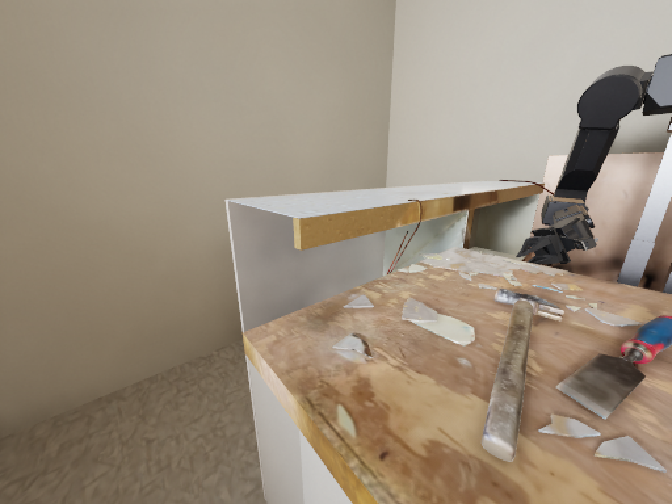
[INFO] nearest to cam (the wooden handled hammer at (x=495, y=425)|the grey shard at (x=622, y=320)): wooden handled hammer
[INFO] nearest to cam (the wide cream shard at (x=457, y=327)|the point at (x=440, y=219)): wide cream shard at (x=457, y=327)
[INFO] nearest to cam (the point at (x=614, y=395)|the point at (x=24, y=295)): point at (x=614, y=395)
